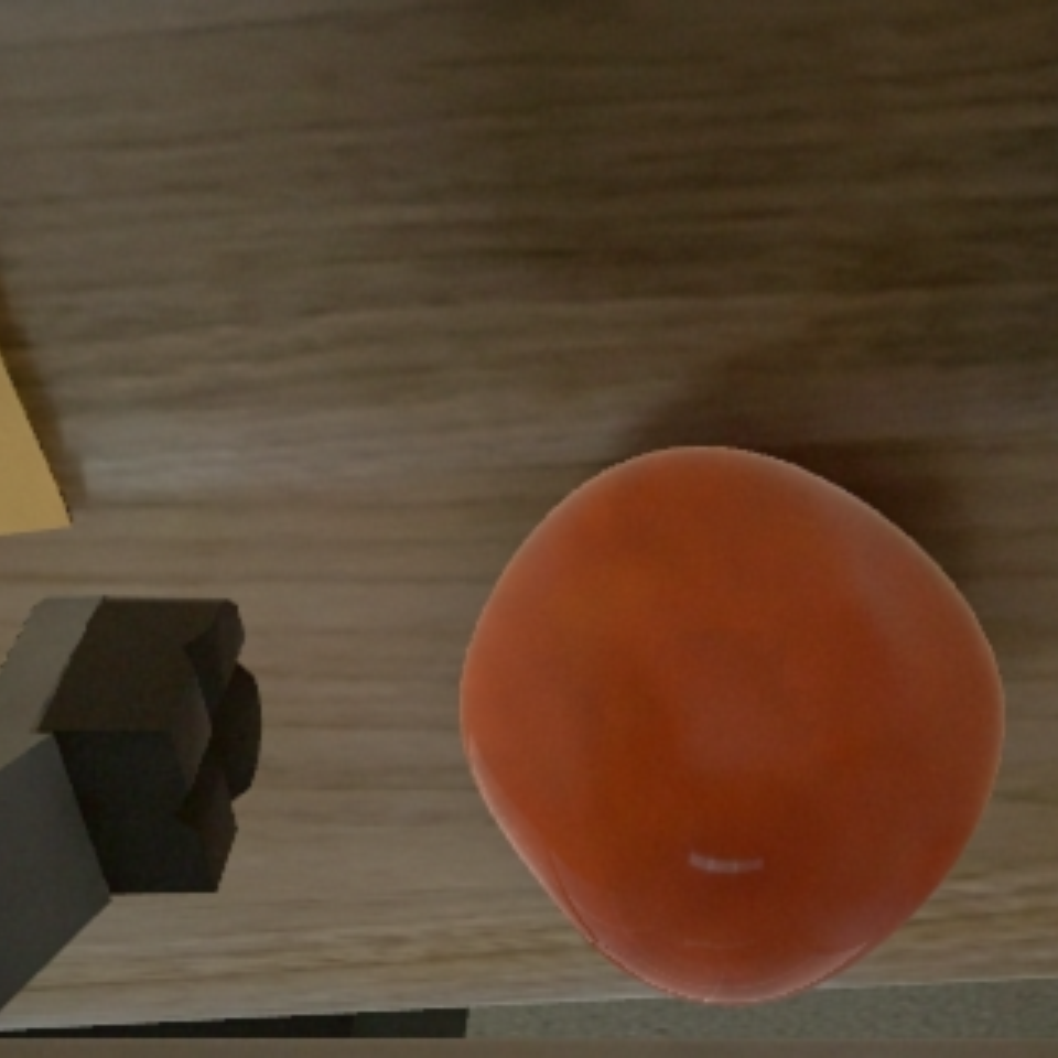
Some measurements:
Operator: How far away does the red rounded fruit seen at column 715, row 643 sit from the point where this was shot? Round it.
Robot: about 14 centimeters
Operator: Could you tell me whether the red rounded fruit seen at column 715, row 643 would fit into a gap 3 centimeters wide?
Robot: no
